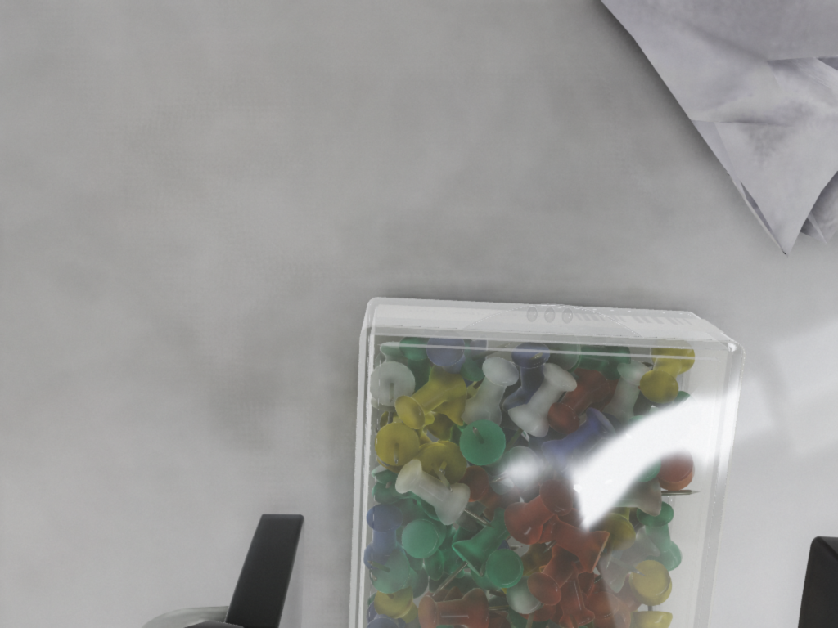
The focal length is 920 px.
### How far would my fingertips travel in a straight line to get to the spot at pixel (757,618)? Use centimetres. Roughly is fine.
7 centimeters

### Is the robot's tool lined up with the spot at pixel (632,17), allowing 4 centimeters of error?
no

### depth of the spot at pixel (632,17)
Use centimetres. Roughly is fine.
16 centimeters

